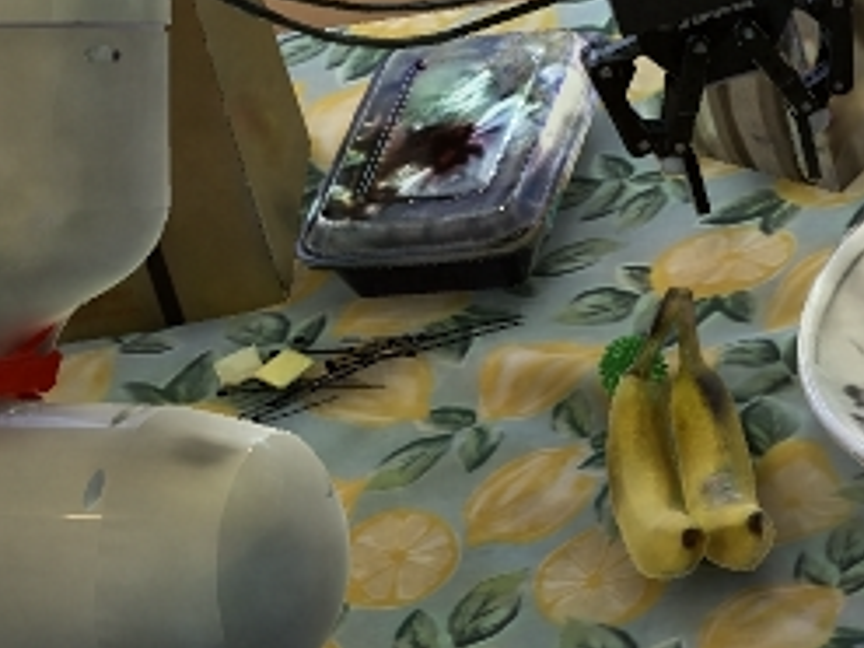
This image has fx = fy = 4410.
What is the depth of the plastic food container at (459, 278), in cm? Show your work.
True span: about 10.9 cm
Opposite edges: (350, 288), (535, 263)
Span in the image = sqrt((535 - 350)^2 + (288 - 263)^2) = 187 px
Depth = focal length * true span / span in the image = 4410 * 10.9 / 187 = 257.1 cm
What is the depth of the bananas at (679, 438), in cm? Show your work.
True span: about 7.2 cm
Opposite edges: (605, 461), (738, 420)
Span in the image = sqrt((738 - 605)^2 + (461 - 420)^2) = 139 px
Depth = focal length * true span / span in the image = 4410 * 7.2 / 139 = 228.4 cm
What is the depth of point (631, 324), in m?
2.431
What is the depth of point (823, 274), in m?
2.307
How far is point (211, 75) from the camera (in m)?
2.450
